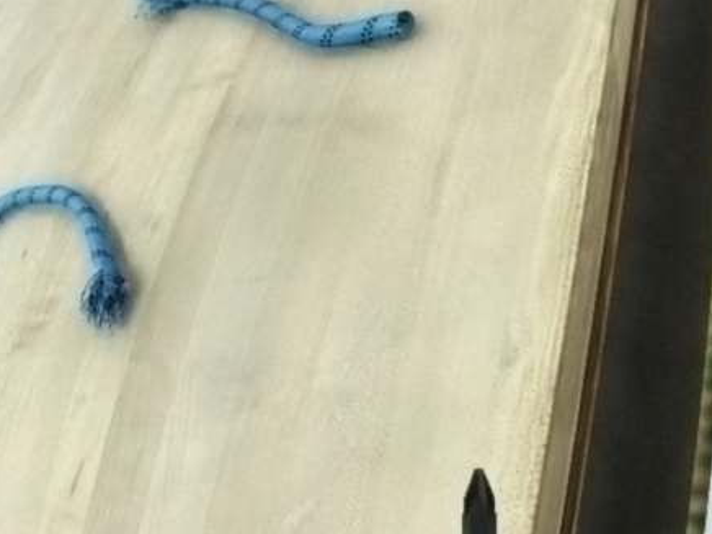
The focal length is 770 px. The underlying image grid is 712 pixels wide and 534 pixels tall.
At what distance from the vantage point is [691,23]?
20.34 inches

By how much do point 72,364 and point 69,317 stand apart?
1.37 inches

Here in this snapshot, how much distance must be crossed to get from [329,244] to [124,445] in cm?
14.5

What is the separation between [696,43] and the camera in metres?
0.51

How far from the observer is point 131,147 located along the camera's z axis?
1.635 feet

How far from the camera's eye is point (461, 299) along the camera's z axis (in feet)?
1.02

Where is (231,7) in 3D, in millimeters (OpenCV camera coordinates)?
(-91, -177, 509)

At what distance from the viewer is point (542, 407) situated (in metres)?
0.27

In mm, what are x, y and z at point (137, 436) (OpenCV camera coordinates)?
(-112, 81, 374)

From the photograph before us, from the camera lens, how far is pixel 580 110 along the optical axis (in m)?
0.33

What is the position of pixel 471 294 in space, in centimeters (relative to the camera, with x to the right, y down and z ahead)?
(4.7, 1.1, 31.1)

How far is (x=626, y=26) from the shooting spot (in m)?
0.37

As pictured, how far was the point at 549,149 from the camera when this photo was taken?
326mm

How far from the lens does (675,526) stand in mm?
365
